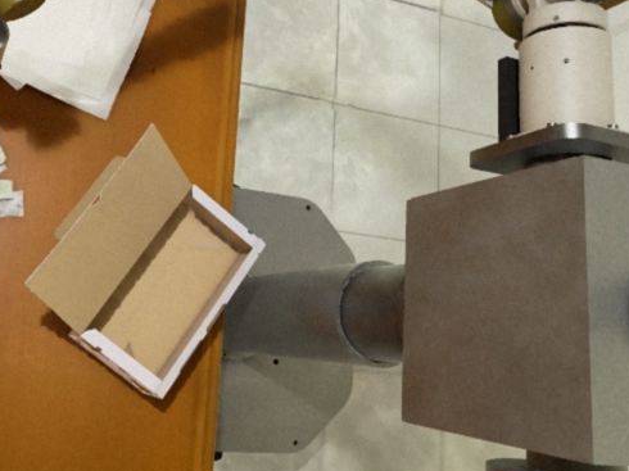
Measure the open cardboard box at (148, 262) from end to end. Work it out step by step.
Actual span ≈ 28.4 cm
Opposite edges: (83, 347), (203, 191)
Apparent span = sqrt((203 - 83)^2 + (347 - 191)^2) = 197 px
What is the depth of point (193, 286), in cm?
114.1
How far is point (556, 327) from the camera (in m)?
0.647
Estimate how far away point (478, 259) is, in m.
0.756
